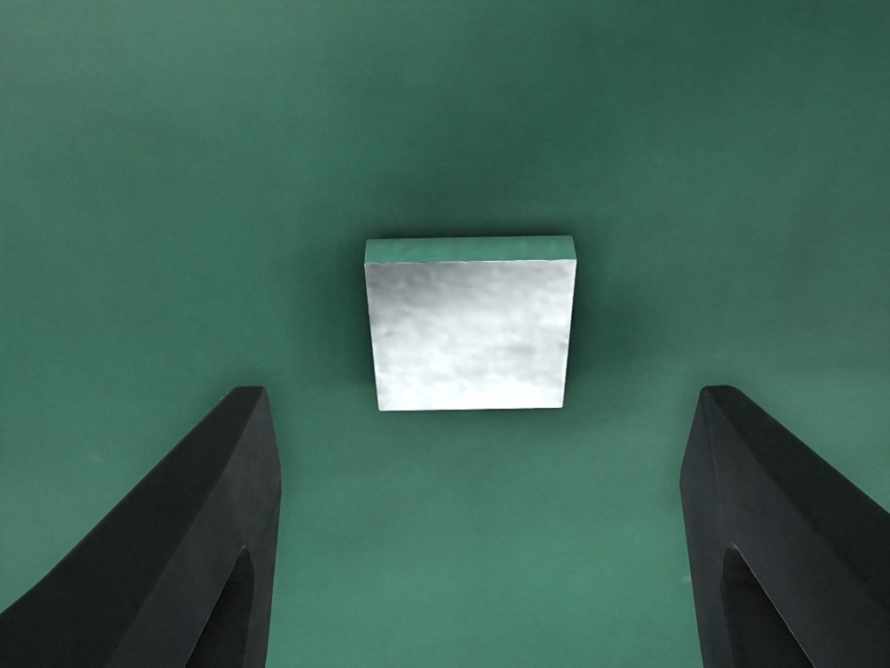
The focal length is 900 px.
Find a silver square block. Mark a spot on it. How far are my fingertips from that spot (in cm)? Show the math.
Where the fingertips would meet: at (482, 431), depth ≈ 9.0 cm
Silver square block: at (424, 339), depth ≈ 9.0 cm
Ahead = object depth − fingertip depth = 9.0 − 9.0 = 0.0 cm
Right of the fingertips ≈ -0.6 cm
Down from the fingertips ≈ -0.9 cm
Total distance = √(ahead² + right² + down²) = √(0.0² + (-0.6)² + (-0.9)²) = 1.1 cm
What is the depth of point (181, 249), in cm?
8.8
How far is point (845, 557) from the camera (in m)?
0.057
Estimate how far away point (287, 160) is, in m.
0.082
